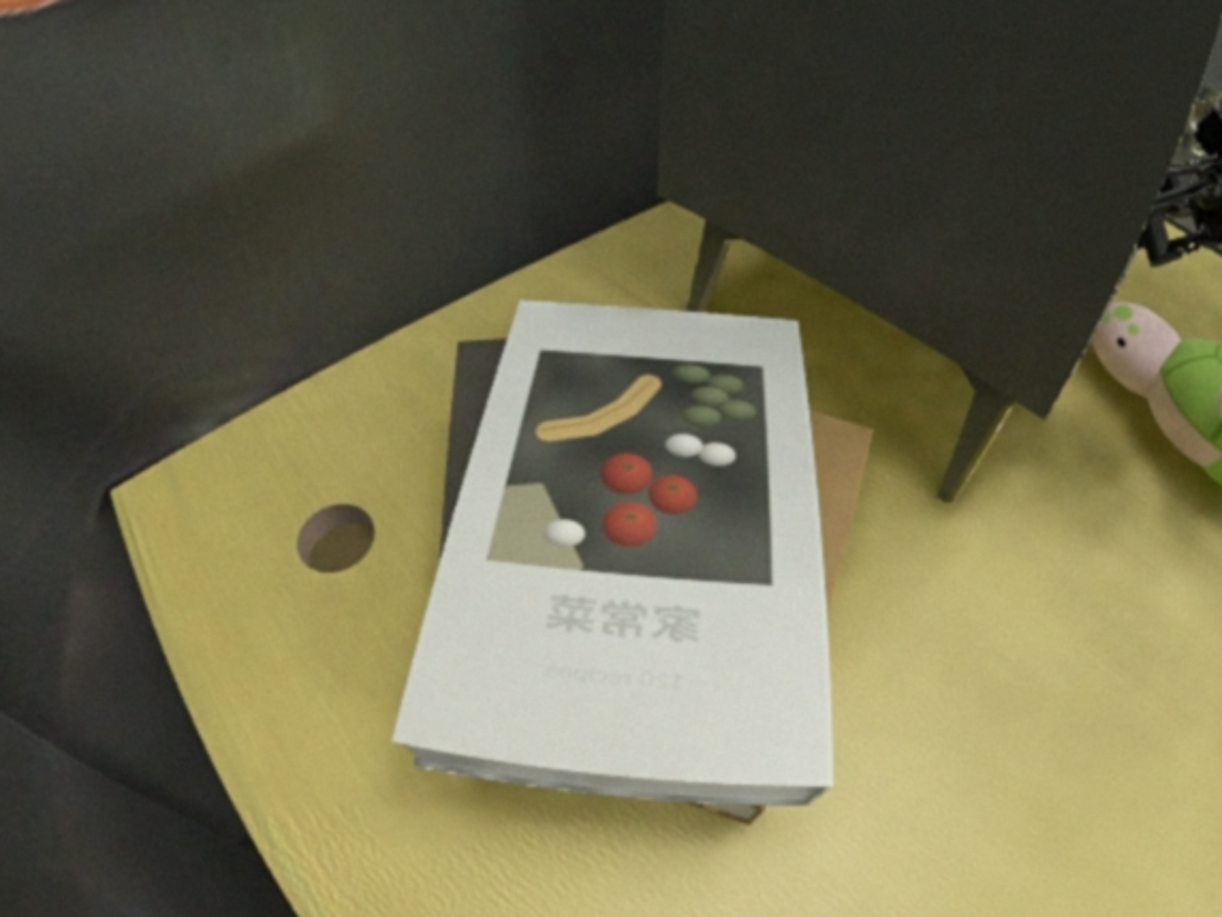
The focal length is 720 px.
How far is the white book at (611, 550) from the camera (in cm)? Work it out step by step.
Real span ≈ 16.7 cm
Edges: (446, 538), (822, 567)
Span in pixels = √((822 - 446)² + (567 - 538)²) = 377 px
Distance from the camera = focal length × real span / span in pixels = 720 × 16.7 / 377 = 31.9 cm
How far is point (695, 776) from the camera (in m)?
0.236
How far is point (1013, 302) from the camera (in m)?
0.341
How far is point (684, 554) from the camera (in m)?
0.305
